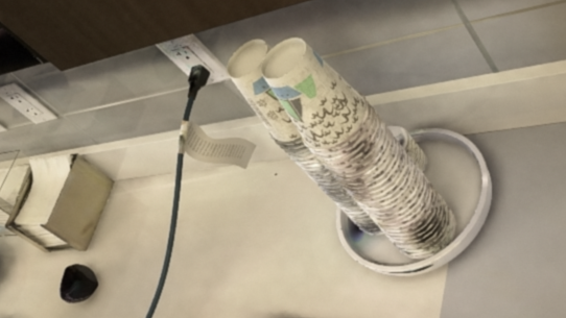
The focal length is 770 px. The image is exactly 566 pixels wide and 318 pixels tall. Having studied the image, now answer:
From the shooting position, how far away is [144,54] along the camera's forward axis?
3.966ft

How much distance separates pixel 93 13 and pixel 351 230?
26.52 inches

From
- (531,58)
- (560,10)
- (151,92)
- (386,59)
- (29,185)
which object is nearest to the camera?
(560,10)

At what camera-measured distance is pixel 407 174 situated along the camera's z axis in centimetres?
94.6

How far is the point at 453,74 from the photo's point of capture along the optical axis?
1.07 metres

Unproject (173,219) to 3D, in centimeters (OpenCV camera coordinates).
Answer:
(-16.3, 9.1, 114.5)

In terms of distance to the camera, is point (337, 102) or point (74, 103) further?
point (74, 103)

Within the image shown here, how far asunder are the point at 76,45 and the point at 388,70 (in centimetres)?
58.9

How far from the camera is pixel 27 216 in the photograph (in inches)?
60.30

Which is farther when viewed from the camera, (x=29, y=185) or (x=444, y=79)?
(x=29, y=185)

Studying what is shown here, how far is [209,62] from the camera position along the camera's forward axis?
117.0 centimetres

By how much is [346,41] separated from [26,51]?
1.720 feet

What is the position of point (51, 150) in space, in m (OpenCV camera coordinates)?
(-0.484, -0.018, 1.593)

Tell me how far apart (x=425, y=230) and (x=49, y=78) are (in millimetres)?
725

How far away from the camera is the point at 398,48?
1.05 m

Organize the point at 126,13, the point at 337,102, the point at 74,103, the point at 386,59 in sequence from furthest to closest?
1. the point at 74,103
2. the point at 386,59
3. the point at 337,102
4. the point at 126,13

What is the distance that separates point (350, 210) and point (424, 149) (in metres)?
0.17

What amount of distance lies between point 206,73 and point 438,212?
0.42 m

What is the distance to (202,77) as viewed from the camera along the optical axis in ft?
3.85

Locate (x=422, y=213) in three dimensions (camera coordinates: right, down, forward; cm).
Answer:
(17.5, 6.8, 98.2)

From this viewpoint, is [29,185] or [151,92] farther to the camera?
[29,185]

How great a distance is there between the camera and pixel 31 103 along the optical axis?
142.8 centimetres

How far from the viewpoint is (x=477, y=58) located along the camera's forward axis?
1.03 meters
